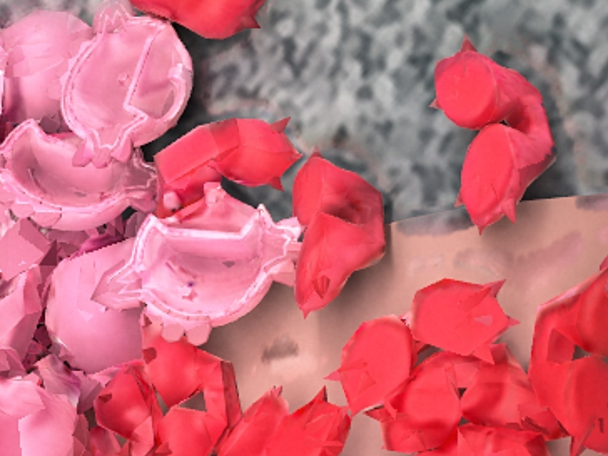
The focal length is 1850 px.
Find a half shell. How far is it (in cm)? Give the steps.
Pixel: (136, 65)
Opposite edges: (71, 164), (164, 20)
Size in the image = sqrt((164 - 71)^2 + (164 - 20)^2) = 171 px
Real size: about 3.5 cm
Depth = focal length * real size / size in the image = 1850 * 3.5 / 171 = 37.9 cm
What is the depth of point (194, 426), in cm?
34.8
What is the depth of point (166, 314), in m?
0.351
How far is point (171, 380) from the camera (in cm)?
35.0
